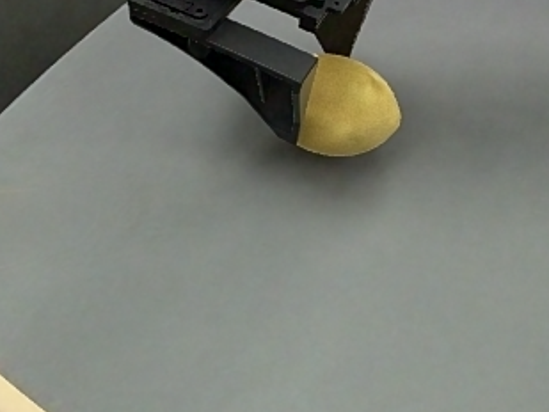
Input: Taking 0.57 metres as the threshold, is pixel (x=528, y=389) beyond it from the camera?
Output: no
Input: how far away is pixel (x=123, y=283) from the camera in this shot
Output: roughly 0.326 metres
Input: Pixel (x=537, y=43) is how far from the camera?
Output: roughly 0.411 metres
